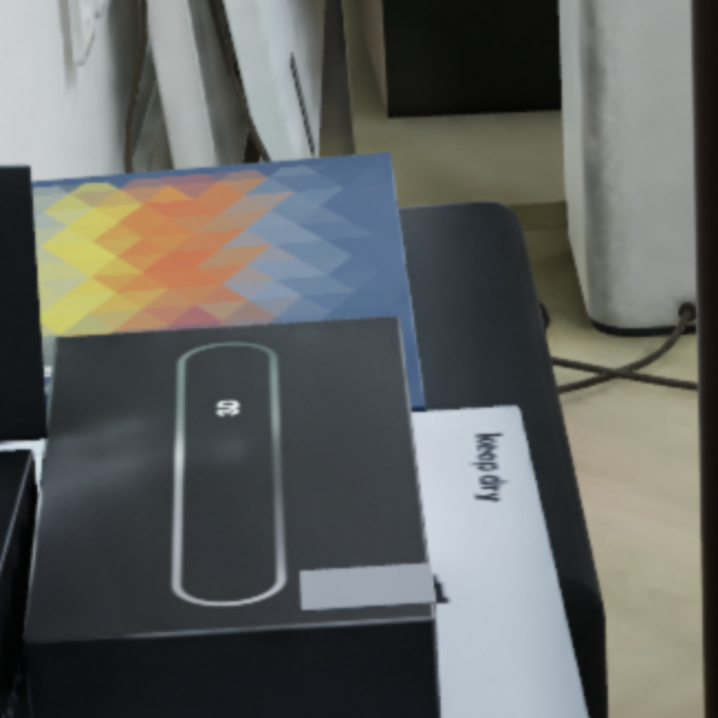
How far from the camera would you say pixel column 514, row 254 is, in m? Use a full sentence. In camera coordinates, pixel column 514, row 254 has a depth of 1.57 meters.
depth from camera for pixel column 479, row 243
Answer in m. Use a full sentence. The depth of pixel column 479, row 243 is 1.57 meters.
In terms of depth, which comes first from the camera: pixel column 194, row 201 or pixel column 591, row 111? Use a full sentence. Of pixel column 591, row 111 and pixel column 194, row 201, the one nearer the lens is pixel column 194, row 201.
More than 1.6 meters between the camera and pixel column 18, row 639? Write 1 for yes and 0 for no. 0
Checking: how far is pixel column 269, row 223 from my camera right now, in m? Use a full sentence. The depth at pixel column 269, row 223 is 1.48 meters.
From this vantage point, how far off is pixel column 622, row 538, in m? Use a full sentence. Relative to the camera, pixel column 622, row 538 sits at a depth of 2.44 meters.
